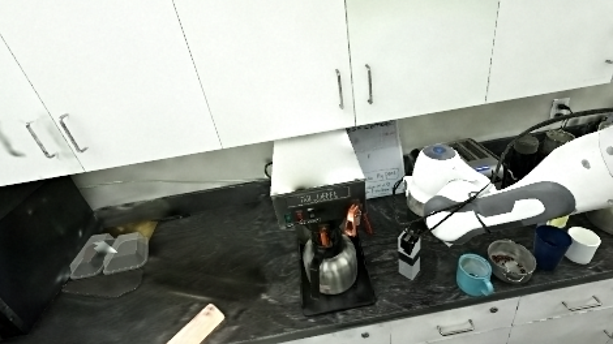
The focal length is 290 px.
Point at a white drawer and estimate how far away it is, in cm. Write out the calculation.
Location: (501, 318)
Opposite edges: (390, 335), (515, 311)
Size in pixels = √((515 − 390)² + (335 − 311)²) = 127 px
Actual size ≈ 39.5 cm
Distance = focal length × actual size ÷ size in pixels = 290 × 39.5 ÷ 127 = 90.2 cm
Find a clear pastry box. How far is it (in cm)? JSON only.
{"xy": [107, 254], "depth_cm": 109.1}
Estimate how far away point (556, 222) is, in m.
0.962
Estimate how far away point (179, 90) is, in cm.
76.3
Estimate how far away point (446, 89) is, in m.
0.843
